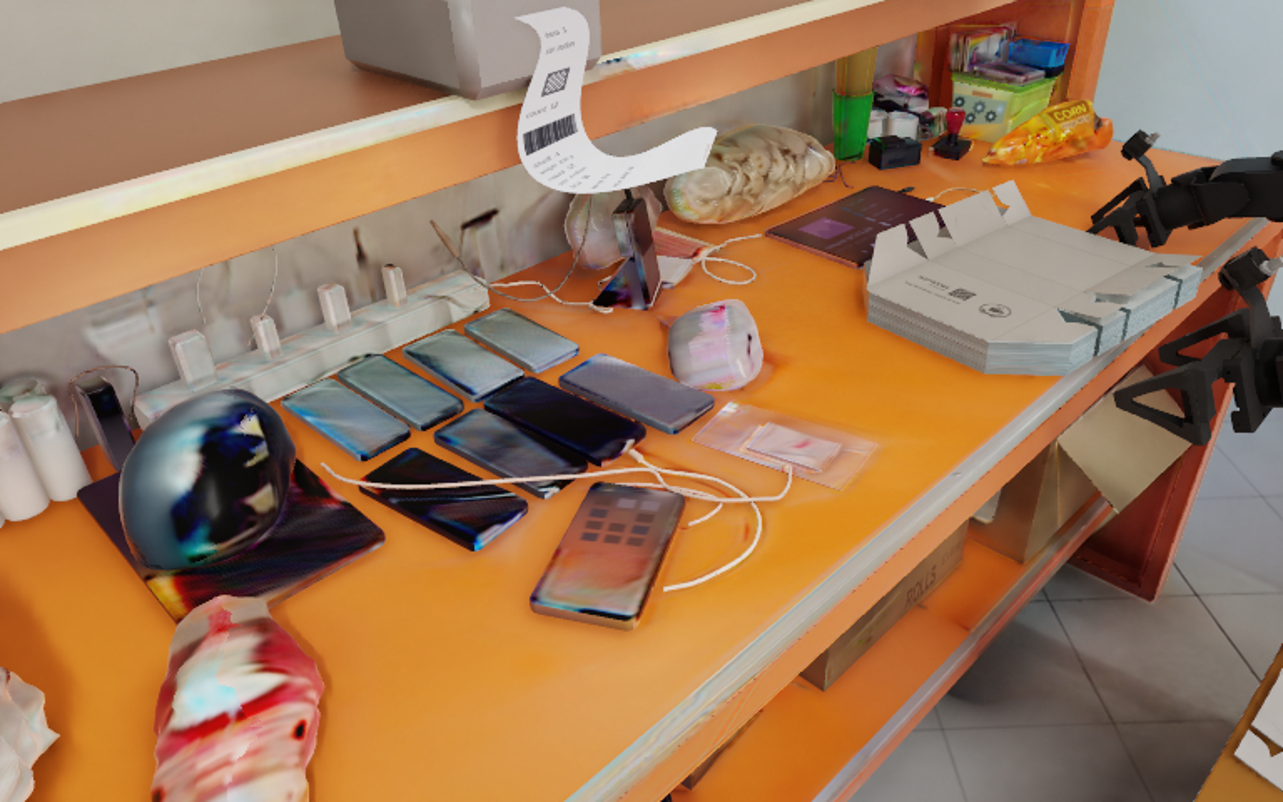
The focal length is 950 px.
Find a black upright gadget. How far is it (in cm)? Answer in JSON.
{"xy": [633, 284], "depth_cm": 116.6}
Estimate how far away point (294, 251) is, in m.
1.06
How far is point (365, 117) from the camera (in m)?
0.72
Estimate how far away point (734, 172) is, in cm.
133.0
